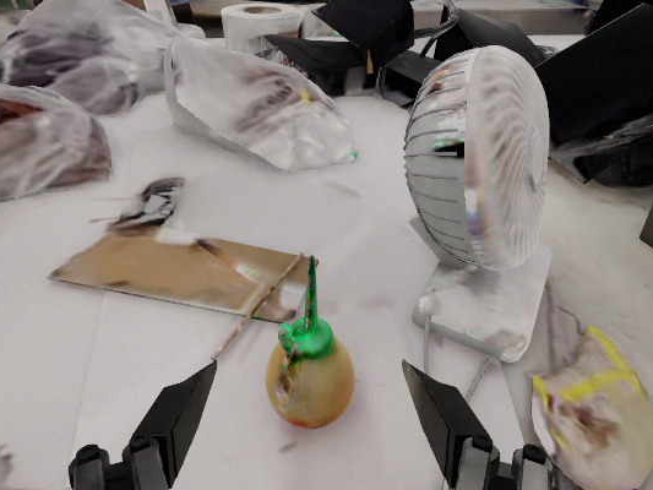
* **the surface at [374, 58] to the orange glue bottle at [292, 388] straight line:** 0.66 metres
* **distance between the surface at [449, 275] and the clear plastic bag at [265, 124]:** 0.33 metres
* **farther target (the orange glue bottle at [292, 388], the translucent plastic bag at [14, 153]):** the translucent plastic bag
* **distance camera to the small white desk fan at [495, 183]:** 0.22 metres
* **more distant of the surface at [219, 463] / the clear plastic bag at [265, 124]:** the clear plastic bag at [265, 124]
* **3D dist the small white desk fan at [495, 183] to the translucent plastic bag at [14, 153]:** 0.56 metres
